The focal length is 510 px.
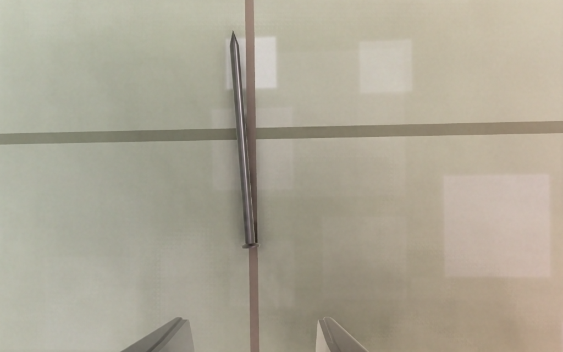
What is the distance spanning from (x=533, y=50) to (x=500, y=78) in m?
0.014

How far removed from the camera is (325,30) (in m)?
0.176

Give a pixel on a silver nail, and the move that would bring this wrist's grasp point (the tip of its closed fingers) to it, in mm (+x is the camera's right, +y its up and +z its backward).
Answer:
[236, 78], offset (-10, 65, -71)

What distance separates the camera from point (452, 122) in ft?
0.562

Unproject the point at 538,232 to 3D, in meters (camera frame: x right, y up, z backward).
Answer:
(0.085, -0.019, -0.169)

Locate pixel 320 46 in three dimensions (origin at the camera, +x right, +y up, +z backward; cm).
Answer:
(1.3, 4.4, -17.6)

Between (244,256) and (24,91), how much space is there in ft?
0.328

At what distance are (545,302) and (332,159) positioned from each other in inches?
3.32

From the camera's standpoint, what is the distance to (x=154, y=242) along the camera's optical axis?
0.182 m

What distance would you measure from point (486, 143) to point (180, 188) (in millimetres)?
105

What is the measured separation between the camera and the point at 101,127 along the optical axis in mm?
184

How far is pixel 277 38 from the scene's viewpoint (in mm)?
177

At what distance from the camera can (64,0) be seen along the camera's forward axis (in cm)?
18.5

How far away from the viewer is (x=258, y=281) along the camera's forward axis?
0.585 ft

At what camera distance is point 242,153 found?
6.85 inches
